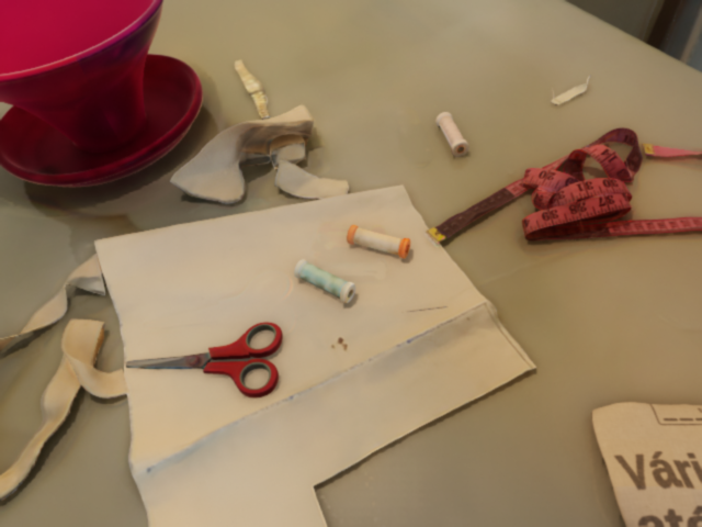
What's the depth to the cream thread spool at pixel (371, 240)?
A. 880mm
B. 465mm

B. 465mm

So how far away from us is the large flat cream fabric at pixel (239, 462) in this picture?
A. 363mm
B. 1035mm
C. 1748mm
D. 613mm

A. 363mm

Which is farther from the spot the photo was taken from, the red scissors at pixel (214, 352) or the crumpled cream fabric offcut at pixel (202, 175)?
A. the crumpled cream fabric offcut
B. the red scissors

A. the crumpled cream fabric offcut

Which is further into the scene, the point at (10, 127) or the mint green thread spool at pixel (330, 283)?
A. the mint green thread spool at pixel (330, 283)
B. the point at (10, 127)

B. the point at (10, 127)

From the red scissors at pixel (214, 352), how far is the pink measuring tape at pixel (579, 206)?
A. 213mm
B. 82mm
C. 132mm
D. 344mm

D. 344mm

If you stretched a string from the cream thread spool at pixel (371, 240) straight to the crumpled cream fabric offcut at pixel (202, 175), how long would it be?
A. 608mm
B. 210mm
C. 357mm
D. 1035mm

B. 210mm

